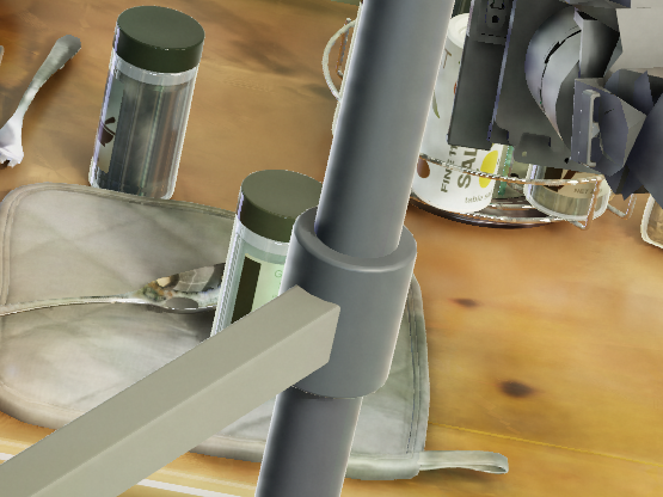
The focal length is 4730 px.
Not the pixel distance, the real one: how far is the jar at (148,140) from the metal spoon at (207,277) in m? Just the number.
0.09
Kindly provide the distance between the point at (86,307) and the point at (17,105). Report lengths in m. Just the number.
0.21
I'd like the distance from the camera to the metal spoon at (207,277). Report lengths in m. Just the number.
2.26
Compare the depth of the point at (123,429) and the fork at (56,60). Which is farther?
fork at (56,60)
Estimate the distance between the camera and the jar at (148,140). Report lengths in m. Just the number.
2.32
